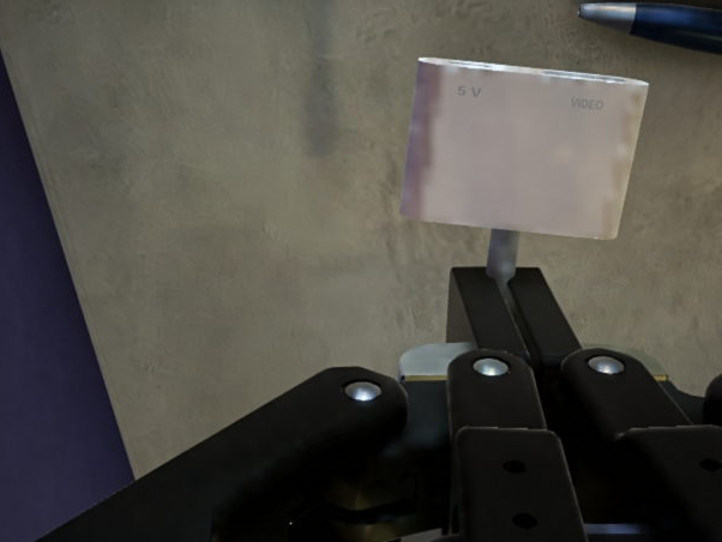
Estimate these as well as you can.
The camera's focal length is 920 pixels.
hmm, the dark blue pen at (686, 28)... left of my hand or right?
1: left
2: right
2
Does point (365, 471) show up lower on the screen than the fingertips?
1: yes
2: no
1
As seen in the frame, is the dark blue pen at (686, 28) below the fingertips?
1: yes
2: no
2
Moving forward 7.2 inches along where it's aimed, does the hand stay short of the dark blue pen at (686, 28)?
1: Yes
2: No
2
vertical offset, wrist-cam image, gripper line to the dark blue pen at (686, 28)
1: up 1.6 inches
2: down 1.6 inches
1
